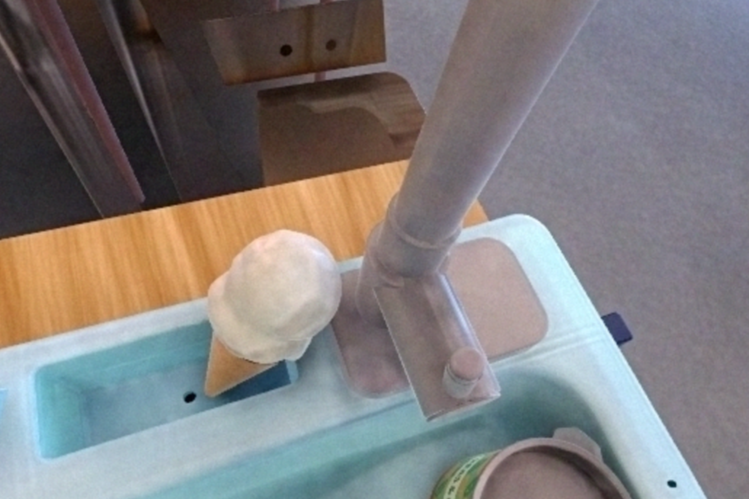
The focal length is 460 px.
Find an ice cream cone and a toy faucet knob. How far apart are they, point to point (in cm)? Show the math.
Ice cream cone: pixel (266, 285), depth ~ 13.7 cm
Toy faucet knob: pixel (454, 380), depth ~ 10.5 cm
Gap in the image plane ~ 5.4 cm
Depth gap = 13.7 - 10.5 = 3.2 cm
Straight-line distance = sqrt(gap in the image plane**2 + depth gap**2) = sqrt(5.4**2 + 3.2**2) = 6.3 cm
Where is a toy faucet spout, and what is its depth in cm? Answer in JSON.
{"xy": [490, 101], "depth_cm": 8.2}
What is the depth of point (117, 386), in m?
0.204
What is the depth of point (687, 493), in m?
0.176
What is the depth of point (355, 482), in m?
0.216
